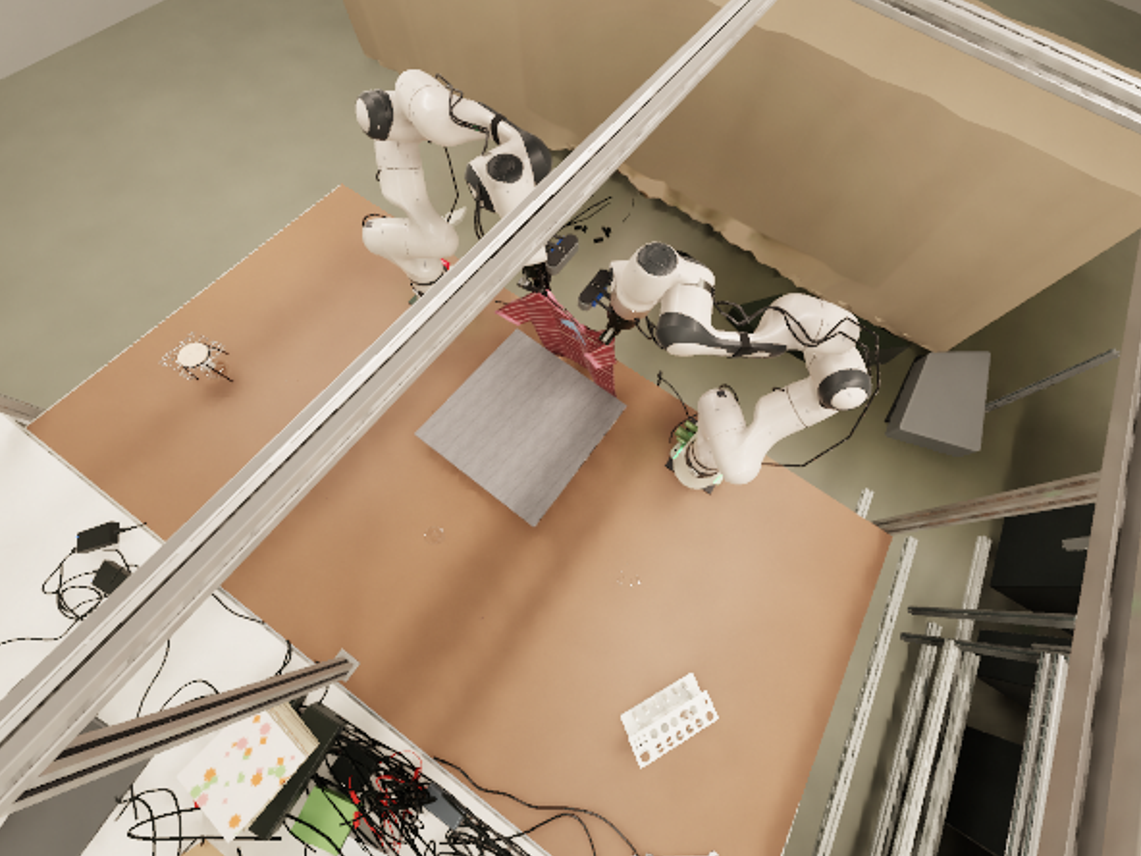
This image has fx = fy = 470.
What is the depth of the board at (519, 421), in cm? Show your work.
Actual size ~ 46.1 cm
Edge pixels: (474, 480), (565, 362)
Size in the image = sqrt((565 - 474)**2 + (480 - 362)**2) = 149 px
Distance = focal length * actual size / size in the image = 470 * 46.1 / 149 = 145.4 cm
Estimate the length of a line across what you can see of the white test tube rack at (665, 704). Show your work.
Actual size ~ 21.7 cm
Edge pixels: (630, 741), (707, 695)
Size in the image = sqrt((707 - 630)**2 + (741 - 695)**2) = 90 px
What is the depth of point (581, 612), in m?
1.337
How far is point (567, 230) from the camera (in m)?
2.785
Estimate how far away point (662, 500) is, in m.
1.489
